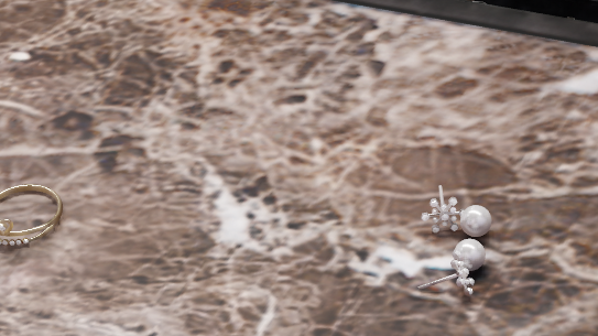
> What's the distance between the gold ring at pixel (x=23, y=187) and the pearl earring at pixel (x=476, y=221)?
1) 4.4in
2) 19.8in
3) 12.0in
4) 7.3in
1) 4.4in
> I need the actual distance from point (x=479, y=128) to point (x=224, y=180), not the on-screen one.
1) 2.4in
2) 1.7in
1) 2.4in
> Point (x=187, y=299) to point (x=47, y=305), how far?
1) 4.1in
2) 1.3in
3) 2.3in
2) 1.3in
> I need the actual distance from point (x=176, y=302) to point (x=76, y=29), not the on-screen one.
1) 4.4in
2) 6.5in
3) 3.0in
1) 4.4in
> Guess how far the pearl earring at pixel (x=476, y=221) is from the lens.
1) 25.7in
2) 38.7in
1) 25.7in
> Guess how far the gold ring at pixel (x=23, y=187) is from the lens.
1) 27.2in
2) 43.7in
1) 27.2in
> For this image, determine the depth of point (x=187, y=299).
1) 25.8in
2) 5.4in
3) 56.1in
4) 11.8in
1) 25.8in
> What's the camera's distance to point (x=176, y=302)?
1) 99.6in
2) 50.6in
3) 25.8in
3) 25.8in
